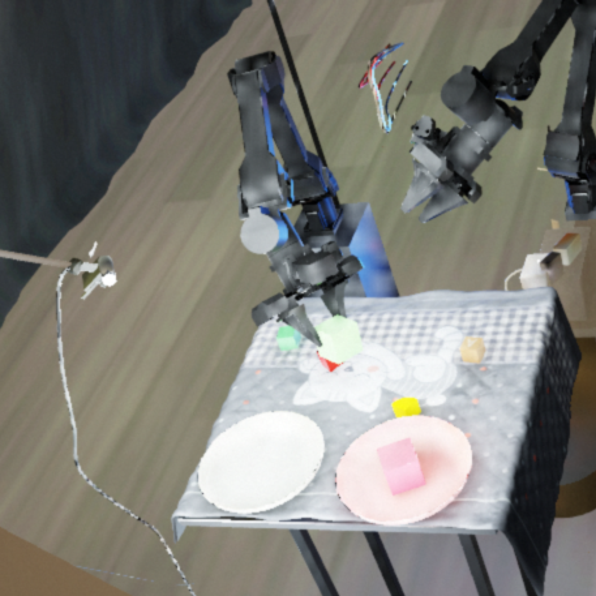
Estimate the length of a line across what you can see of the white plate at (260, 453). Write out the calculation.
Real size ≈ 19.8 cm
Edges: (200, 492), (320, 432)
Apparent size = √((320 − 200)² + (492 − 432)²) = 134 px
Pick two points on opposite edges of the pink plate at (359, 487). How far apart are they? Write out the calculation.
Real size ≈ 19.6 cm
Edges: (336, 470), (470, 470)
Apparent size = 470 − 336 = 134 px
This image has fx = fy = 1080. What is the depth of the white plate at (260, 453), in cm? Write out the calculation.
Depth = focal length × real size / apparent size = 1080 × 19.8 / 134 = 159.6 cm
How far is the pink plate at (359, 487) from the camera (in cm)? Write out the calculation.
Depth = focal length × real size / apparent size = 1080 × 19.6 / 134 = 158.0 cm
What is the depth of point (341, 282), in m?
1.67
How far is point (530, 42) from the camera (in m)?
1.61
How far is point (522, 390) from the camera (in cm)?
160.1
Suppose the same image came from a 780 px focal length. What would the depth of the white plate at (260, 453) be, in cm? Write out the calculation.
Depth = focal length × real size / apparent size = 780 × 19.8 / 134 = 115.3 cm
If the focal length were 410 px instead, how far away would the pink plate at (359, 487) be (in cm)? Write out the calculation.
Depth = focal length × real size / apparent size = 410 × 19.6 / 134 = 60.0 cm
